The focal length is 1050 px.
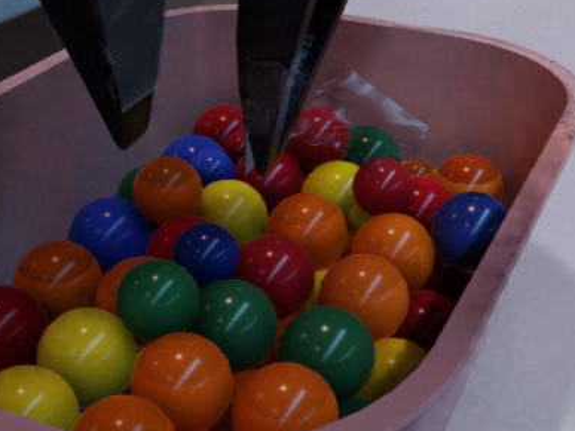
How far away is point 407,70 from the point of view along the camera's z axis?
263 millimetres

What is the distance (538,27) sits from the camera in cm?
41.4

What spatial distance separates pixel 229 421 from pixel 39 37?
2.073ft

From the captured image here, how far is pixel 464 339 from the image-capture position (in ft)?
0.471

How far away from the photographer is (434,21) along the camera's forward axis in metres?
0.422

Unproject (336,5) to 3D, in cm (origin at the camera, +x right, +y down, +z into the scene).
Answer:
(0.8, -3.6, 17.7)

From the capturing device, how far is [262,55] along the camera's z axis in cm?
16.4

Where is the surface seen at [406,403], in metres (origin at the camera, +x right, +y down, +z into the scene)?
(0.015, 0.024, 0.131)

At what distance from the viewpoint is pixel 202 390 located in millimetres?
171

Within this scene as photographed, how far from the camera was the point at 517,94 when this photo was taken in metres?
0.247

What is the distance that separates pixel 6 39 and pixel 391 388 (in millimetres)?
608

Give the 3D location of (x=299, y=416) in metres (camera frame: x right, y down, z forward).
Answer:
(0.002, 0.031, 0.164)

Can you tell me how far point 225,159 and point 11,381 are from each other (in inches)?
3.33

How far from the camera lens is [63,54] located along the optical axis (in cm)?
24.1

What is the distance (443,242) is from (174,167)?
0.187 ft

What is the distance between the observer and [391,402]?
13.2 centimetres
